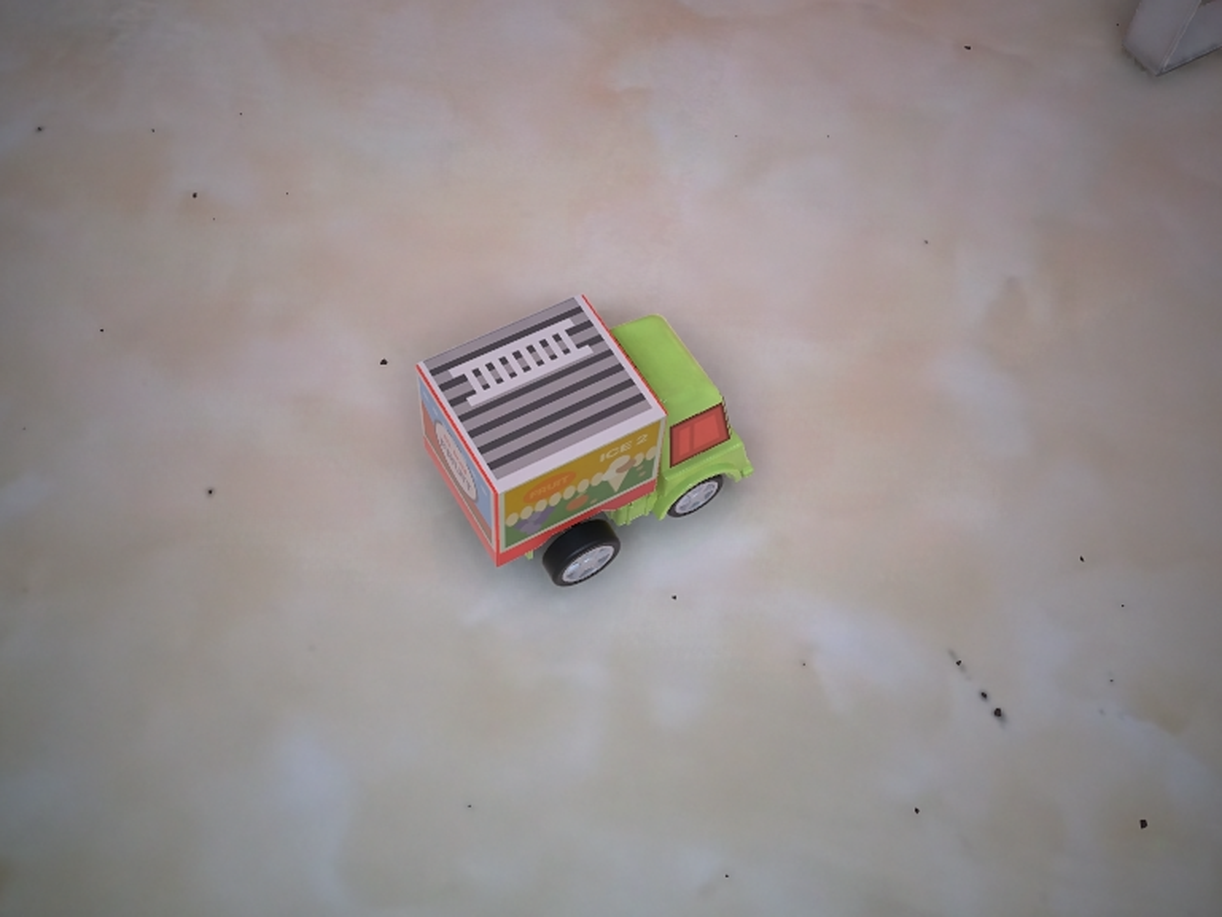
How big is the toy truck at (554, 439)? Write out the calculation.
True span ≈ 4.3 cm
Edges: (456, 498), (693, 356)
Span in the image = √((693 − 456)² + (498 − 356)²) = 276 px
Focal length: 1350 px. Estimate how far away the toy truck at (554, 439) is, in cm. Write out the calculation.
Depth = focal length × true span ÷ span in the image = 1350 × 4.3 ÷ 276 = 21.0 cm
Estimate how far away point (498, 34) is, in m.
0.29
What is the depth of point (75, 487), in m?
0.23
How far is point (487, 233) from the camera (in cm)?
26.1
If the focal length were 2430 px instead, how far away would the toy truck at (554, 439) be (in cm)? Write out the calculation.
Depth = focal length × true span ÷ span in the image = 2430 × 4.3 ÷ 276 = 37.9 cm
